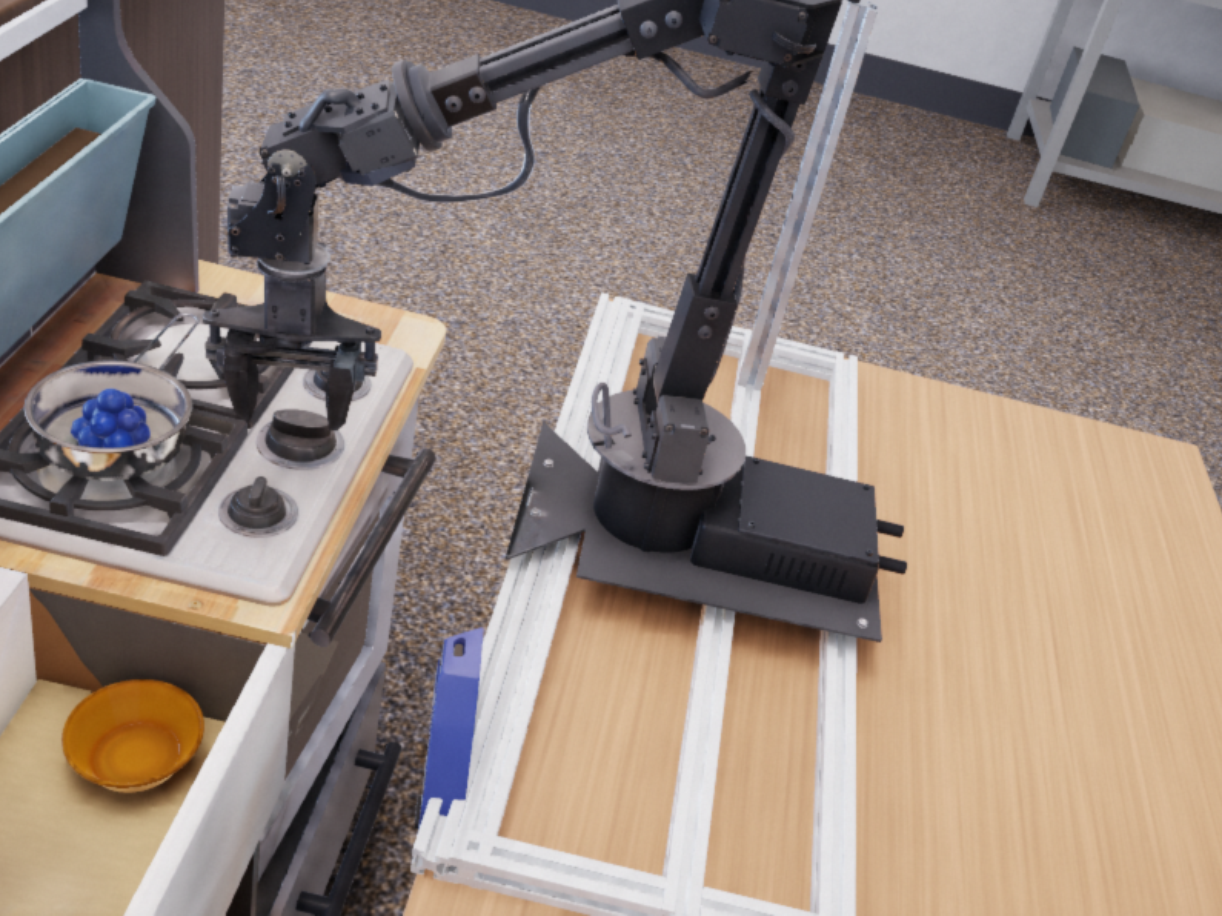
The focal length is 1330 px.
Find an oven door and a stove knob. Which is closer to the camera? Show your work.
Oven door: at (357, 770), depth ≈ 124.9 cm
Stove knob: at (300, 438), depth ≈ 91.0 cm
Compare the depths: 91.0 < 124.9
Closer to the camera: stove knob
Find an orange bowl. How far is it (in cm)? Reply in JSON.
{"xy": [132, 749], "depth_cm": 81.5}
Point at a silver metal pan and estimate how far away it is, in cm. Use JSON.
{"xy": [76, 389], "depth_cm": 87.0}
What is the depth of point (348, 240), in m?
2.24
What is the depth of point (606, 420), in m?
0.84
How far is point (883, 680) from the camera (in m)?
0.88
